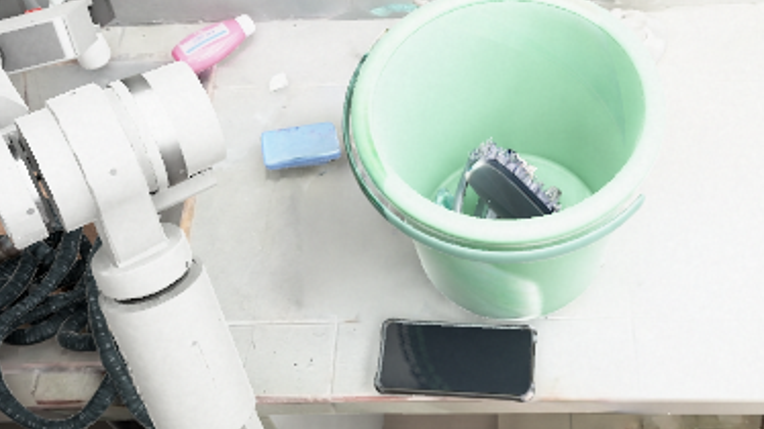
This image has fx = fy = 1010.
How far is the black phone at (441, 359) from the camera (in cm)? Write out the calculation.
True size ≈ 17.9 cm
Edges: (377, 356), (535, 364)
Size in the image = √((535 − 377)² + (364 − 356)²) = 158 px
Distance = focal length × true size ÷ size in the image = 1010 × 17.9 ÷ 158 = 114.4 cm
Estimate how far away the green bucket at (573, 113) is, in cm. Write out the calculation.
True size ≈ 33.0 cm
Edges: (416, 8), (606, 251)
Size in the image = √((606 − 416)² + (251 − 8)²) = 308 px
Distance = focal length × true size ÷ size in the image = 1010 × 33.0 ÷ 308 = 108.2 cm
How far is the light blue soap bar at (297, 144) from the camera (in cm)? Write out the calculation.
True size ≈ 9.9 cm
Edges: (261, 151), (338, 138)
Size in the image = √((338 − 261)² + (151 − 138)²) = 78 px
Distance = focal length × true size ÷ size in the image = 1010 × 9.9 ÷ 78 = 128.2 cm
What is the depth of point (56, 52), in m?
1.000
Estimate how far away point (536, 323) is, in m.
1.174
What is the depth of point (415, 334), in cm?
116.3
